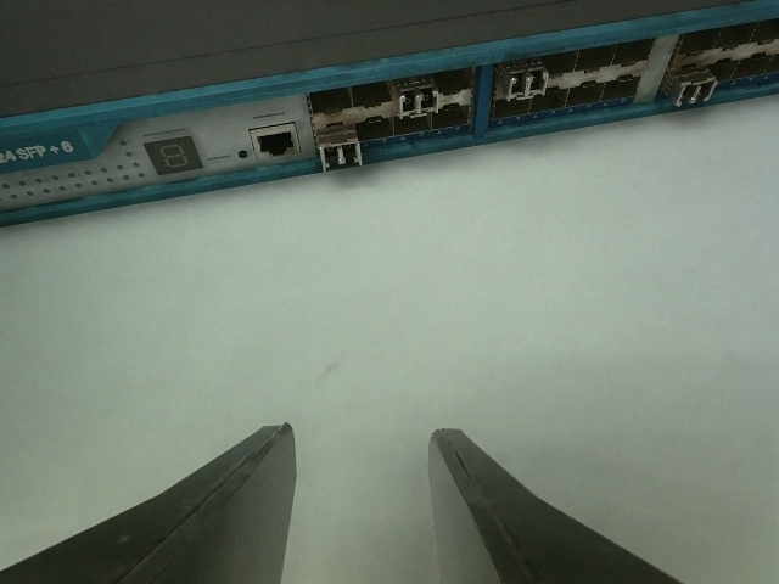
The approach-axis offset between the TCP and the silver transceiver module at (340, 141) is 5.0 inches.
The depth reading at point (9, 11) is 8.6 inches.
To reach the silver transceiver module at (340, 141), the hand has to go left.
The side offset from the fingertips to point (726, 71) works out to 5.4 inches to the right.
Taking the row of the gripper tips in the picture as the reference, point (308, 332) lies above it.
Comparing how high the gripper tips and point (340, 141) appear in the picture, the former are lower.
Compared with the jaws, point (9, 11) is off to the left.
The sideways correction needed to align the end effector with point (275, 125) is 1.4 inches to the left.
